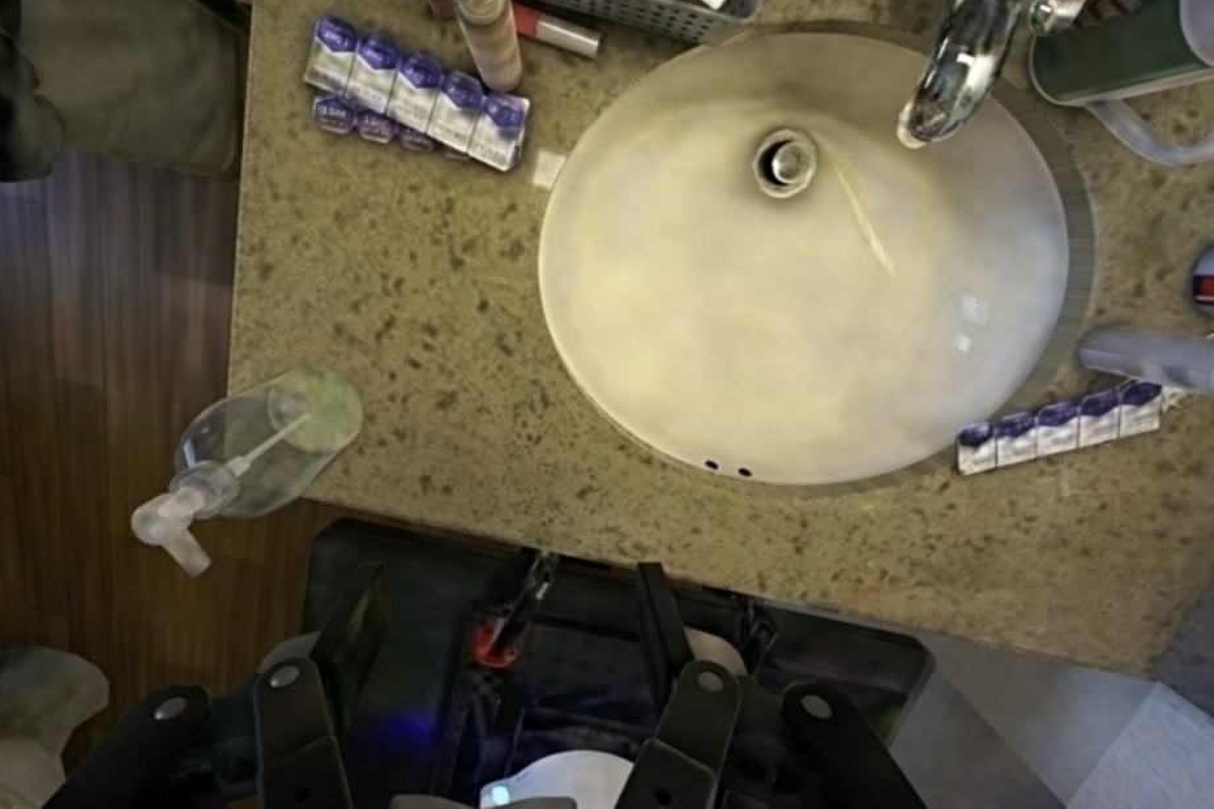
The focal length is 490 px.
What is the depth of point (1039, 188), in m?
0.39
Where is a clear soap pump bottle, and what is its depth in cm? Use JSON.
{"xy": [286, 446], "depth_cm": 29.4}
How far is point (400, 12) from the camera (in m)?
0.33
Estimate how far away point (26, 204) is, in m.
1.17
